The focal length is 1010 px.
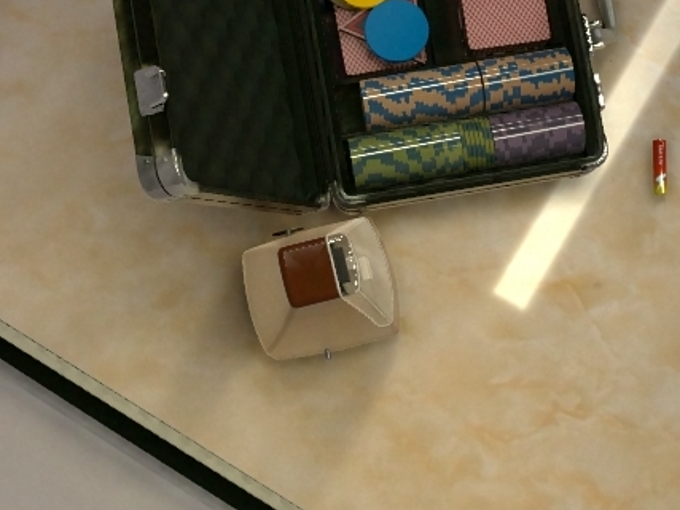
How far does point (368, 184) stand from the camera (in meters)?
0.76

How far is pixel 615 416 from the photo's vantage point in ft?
2.53

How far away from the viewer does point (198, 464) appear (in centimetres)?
84.8

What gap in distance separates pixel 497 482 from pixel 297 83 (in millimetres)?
336

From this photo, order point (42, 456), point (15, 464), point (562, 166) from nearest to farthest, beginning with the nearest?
point (15, 464) → point (42, 456) → point (562, 166)

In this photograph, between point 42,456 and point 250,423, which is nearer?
point 42,456

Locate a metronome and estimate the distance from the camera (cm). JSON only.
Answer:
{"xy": [279, 298], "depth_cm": 61.8}

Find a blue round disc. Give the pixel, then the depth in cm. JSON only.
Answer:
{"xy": [390, 29], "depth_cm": 77.1}

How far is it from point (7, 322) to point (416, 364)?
314 millimetres

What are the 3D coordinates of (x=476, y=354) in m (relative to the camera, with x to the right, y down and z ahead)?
(0.105, 0.076, 0.777)

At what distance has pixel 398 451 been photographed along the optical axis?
0.77 meters

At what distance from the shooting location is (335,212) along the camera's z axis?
2.584 feet

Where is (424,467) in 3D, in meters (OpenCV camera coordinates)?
(0.064, 0.161, 0.770)

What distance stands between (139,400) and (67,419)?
6.2cm

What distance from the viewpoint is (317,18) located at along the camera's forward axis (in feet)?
2.53

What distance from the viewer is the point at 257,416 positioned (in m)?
0.78

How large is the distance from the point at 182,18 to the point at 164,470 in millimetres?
377

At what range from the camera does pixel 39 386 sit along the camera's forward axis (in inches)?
33.28
